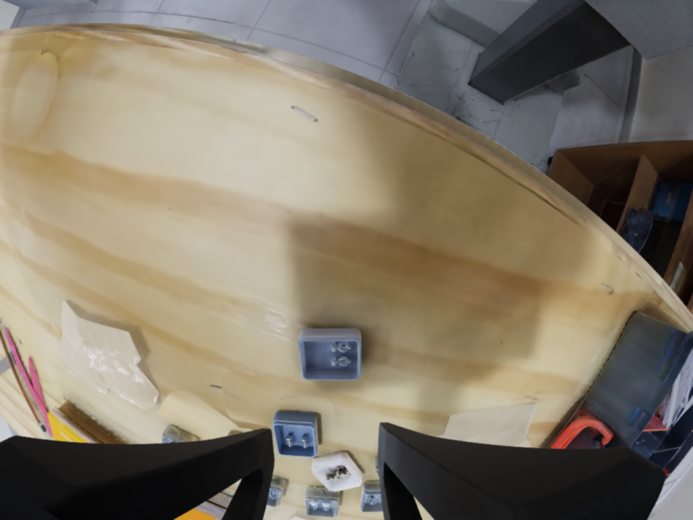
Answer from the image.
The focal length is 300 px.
does the pink strip seen at (39, 403) exceed 3 inches in distance from the camera yes
Tell me if the white box seen at (333, 472) is nearer to the camera than 13 inches. yes
delta depth pixel (133, 442) vs pixel (164, 254)? Tell me briefly. Relative to pixel (164, 254), pixel (133, 442) is further back by 1.2 inches.
Please estimate how far the pink strip seen at (39, 403) lies from pixel (202, 254). Use a full sentence. A string stretched from the pink strip seen at (39, 403) to pixel (202, 254) would measure 9.6 inches.
Please give distance of the earring box seen at (322, 349) from the white box seen at (333, 472). Use a full sentence. The distance separating the earring box seen at (322, 349) and the white box seen at (333, 472) is roughly 3.2 inches.
